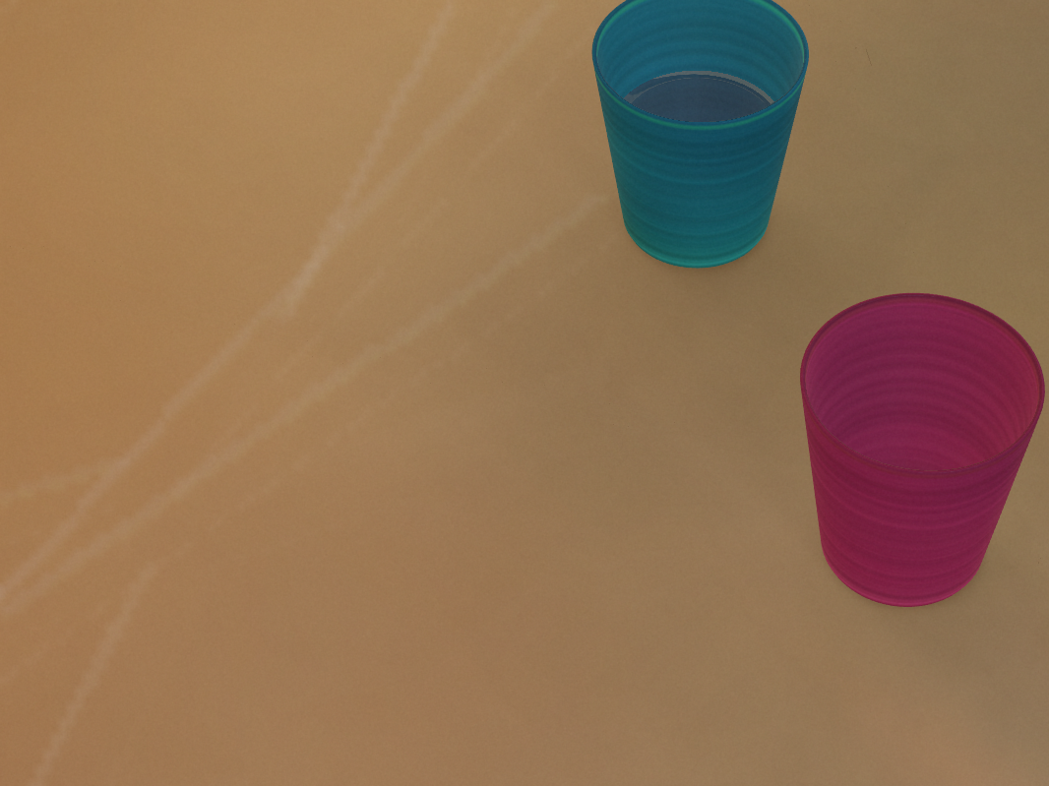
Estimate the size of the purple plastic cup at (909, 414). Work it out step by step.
Real size: about 10.0 cm
Edge pixels: (843, 582), (956, 298)
Size in pixels = sqrt((956 - 843)^2 + (582 - 298)^2) = 306 px
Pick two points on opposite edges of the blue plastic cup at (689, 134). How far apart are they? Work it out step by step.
Real size: about 6.4 cm
Edge pixels: (607, 134), (790, 134)
Size in pixels = 790 - 607 = 183 px
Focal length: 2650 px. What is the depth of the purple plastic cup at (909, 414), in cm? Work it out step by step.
Depth = focal length * real size / size in pixels = 2650 * 10.0 / 306 = 86.6 cm
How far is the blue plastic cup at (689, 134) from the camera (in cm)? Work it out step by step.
Depth = focal length * real size / size in pixels = 2650 * 6.4 / 183 = 92.7 cm
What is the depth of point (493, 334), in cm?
94.7
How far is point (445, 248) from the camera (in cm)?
97.6
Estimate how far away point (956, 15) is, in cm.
106.4
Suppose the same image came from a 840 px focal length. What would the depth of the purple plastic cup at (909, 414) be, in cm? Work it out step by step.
Depth = focal length * real size / size in pixels = 840 * 10.0 / 306 = 27.5 cm
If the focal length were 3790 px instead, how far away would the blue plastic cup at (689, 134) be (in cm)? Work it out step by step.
Depth = focal length * real size / size in pixels = 3790 * 6.4 / 183 = 132.5 cm
